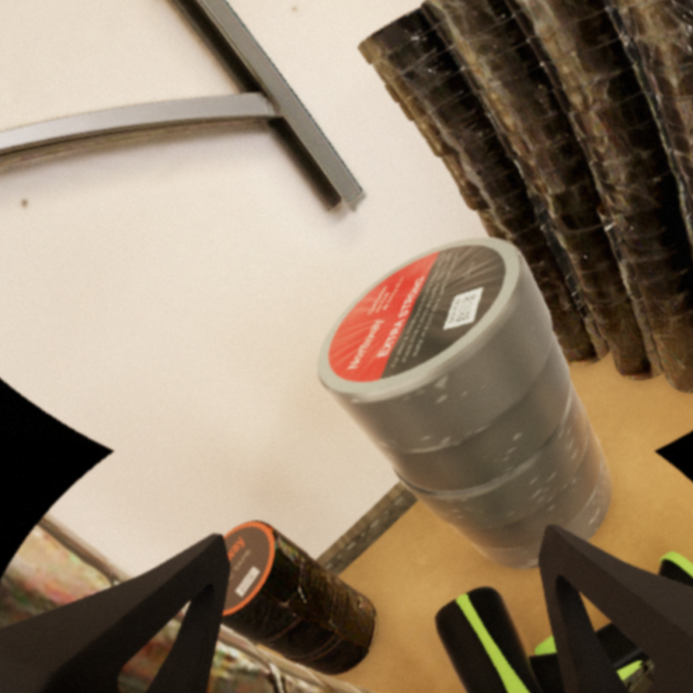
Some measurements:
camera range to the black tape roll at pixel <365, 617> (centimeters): 39.3
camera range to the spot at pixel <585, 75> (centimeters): 22.7
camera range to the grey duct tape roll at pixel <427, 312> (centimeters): 27.5
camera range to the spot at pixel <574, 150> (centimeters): 29.4
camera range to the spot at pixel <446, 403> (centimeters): 23.7
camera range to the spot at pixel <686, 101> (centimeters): 18.8
